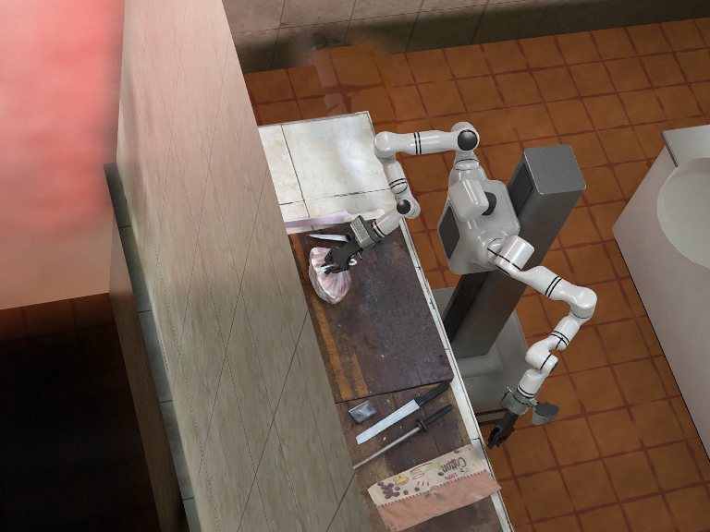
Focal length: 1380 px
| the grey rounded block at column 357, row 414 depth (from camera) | 4.2 m |
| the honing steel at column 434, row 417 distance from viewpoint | 4.3 m |
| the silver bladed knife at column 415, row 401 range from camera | 4.3 m |
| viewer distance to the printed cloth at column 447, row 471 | 4.2 m |
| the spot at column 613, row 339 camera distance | 5.7 m |
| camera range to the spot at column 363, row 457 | 4.2 m |
